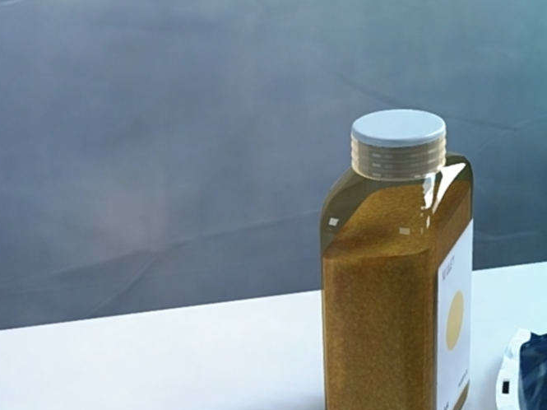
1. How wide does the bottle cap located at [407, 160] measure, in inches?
1.6
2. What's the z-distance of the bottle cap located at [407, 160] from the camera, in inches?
21.2
